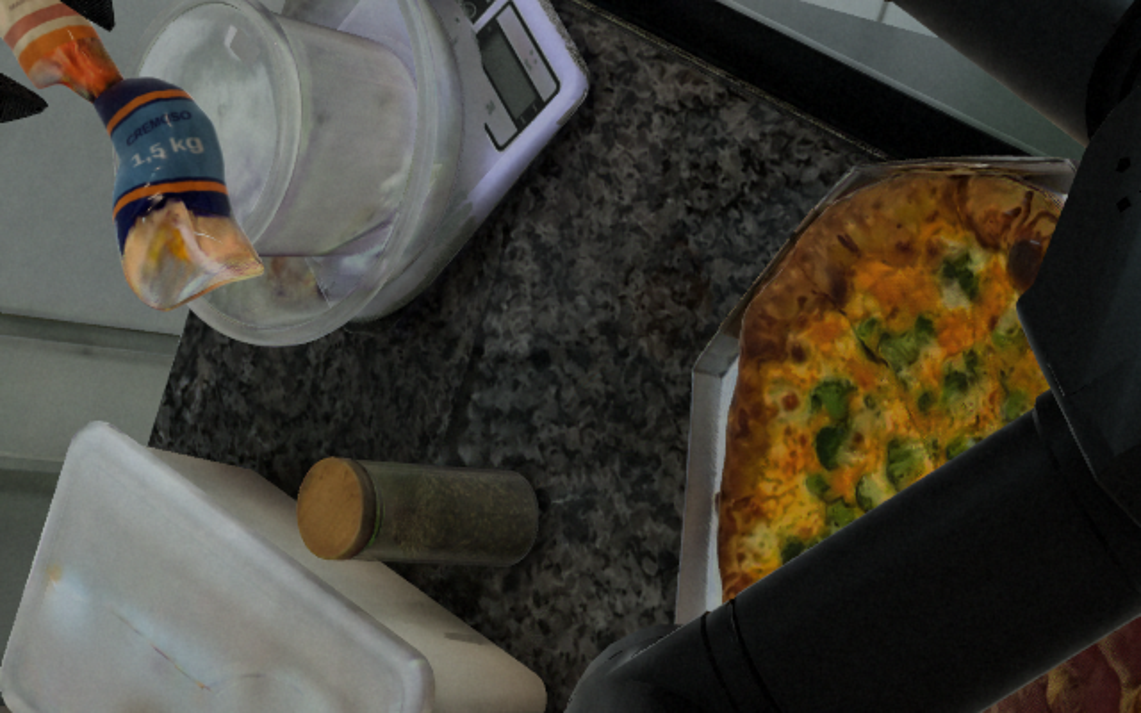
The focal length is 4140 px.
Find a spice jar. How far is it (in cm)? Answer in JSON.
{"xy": [336, 524], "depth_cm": 216.0}
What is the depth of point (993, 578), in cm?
130.9
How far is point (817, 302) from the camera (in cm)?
205.9
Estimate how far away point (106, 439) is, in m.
2.33
